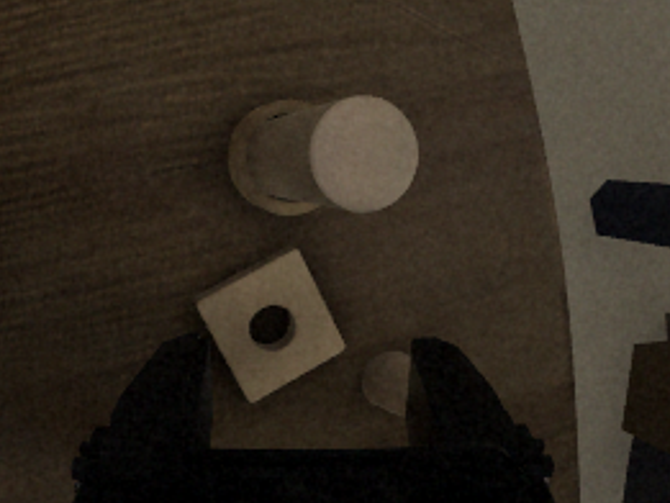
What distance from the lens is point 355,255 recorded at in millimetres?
268

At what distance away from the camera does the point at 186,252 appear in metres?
0.25

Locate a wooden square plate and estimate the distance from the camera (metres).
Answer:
(286, 363), 0.253 metres

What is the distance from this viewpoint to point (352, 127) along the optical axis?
16.4 centimetres

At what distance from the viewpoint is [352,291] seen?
270 mm

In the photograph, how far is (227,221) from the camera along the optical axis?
0.25m

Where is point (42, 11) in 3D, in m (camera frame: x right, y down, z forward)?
(-0.106, -0.085, 0.217)

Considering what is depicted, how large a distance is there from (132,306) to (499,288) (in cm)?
15.5

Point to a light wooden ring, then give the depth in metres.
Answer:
[257, 114], 0.232 metres

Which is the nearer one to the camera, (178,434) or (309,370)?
(178,434)

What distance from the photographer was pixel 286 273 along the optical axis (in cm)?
24.8

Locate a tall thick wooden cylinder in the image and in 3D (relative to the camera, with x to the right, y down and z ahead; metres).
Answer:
[363, 134], at (0.007, -0.029, 0.165)

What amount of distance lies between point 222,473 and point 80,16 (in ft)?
0.57

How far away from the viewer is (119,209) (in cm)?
23.7

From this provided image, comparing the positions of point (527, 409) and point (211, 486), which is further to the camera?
point (527, 409)

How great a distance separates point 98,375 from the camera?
0.24 meters

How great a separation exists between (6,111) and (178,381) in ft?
0.44

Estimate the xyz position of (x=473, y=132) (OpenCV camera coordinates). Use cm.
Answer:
(5.9, -4.9, 27.7)

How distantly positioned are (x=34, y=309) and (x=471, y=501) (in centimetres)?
17.3

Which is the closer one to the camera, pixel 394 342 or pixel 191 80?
pixel 191 80
